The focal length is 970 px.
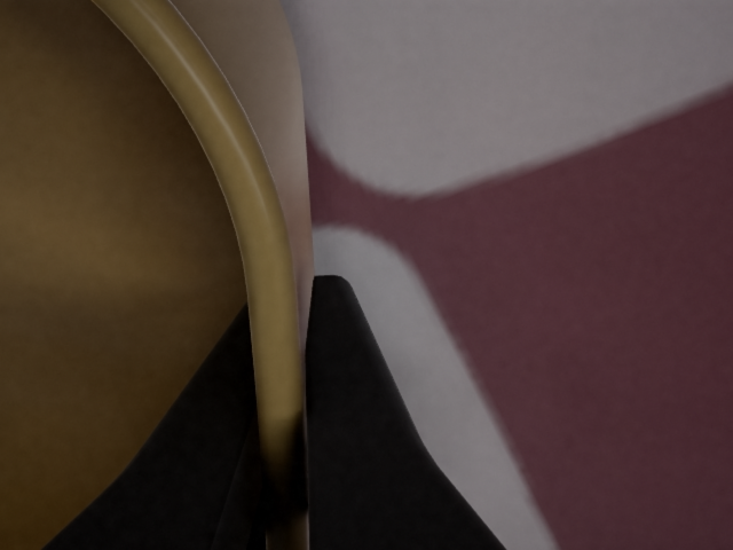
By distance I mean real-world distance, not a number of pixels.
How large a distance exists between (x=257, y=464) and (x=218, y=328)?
3.9 cm

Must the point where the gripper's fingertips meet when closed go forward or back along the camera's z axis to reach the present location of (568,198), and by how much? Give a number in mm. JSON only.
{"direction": "forward", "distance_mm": 20}

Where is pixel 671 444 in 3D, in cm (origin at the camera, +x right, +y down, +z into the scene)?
(4.2, 2.3, 13.4)

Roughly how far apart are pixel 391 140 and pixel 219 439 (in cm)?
5.9

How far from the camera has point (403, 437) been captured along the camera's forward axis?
0.06 metres

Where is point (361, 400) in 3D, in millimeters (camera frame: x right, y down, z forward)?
(0, 9, 68)

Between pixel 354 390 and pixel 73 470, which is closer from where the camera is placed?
pixel 354 390

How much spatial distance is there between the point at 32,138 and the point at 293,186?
0.108 feet

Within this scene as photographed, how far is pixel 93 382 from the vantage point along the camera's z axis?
119 millimetres

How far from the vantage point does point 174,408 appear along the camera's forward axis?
7.3 centimetres

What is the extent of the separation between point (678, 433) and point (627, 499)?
0.01 m

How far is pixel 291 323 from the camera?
64 mm

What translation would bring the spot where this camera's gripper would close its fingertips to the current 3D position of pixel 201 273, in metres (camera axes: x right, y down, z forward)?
(-0.012, -0.006, 0.010)

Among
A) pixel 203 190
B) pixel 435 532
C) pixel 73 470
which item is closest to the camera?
pixel 435 532

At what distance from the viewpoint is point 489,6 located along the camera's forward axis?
4.31 inches

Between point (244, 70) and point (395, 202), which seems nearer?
point (244, 70)

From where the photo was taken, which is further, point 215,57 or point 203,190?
point 203,190

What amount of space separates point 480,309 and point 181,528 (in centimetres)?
7.5

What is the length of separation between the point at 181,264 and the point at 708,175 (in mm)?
62

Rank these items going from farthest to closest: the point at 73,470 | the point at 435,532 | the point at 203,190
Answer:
the point at 73,470 > the point at 203,190 > the point at 435,532

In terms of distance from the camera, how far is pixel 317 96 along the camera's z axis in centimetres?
11.7

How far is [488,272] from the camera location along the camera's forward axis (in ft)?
0.41

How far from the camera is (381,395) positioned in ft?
0.23

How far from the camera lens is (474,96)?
11.5 centimetres

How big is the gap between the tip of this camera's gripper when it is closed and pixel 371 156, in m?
0.03

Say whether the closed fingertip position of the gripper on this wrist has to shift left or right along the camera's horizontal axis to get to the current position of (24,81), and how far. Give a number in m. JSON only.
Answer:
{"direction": "left", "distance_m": 0.029}

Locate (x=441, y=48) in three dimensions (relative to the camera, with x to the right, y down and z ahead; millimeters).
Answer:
(9, -26, 112)
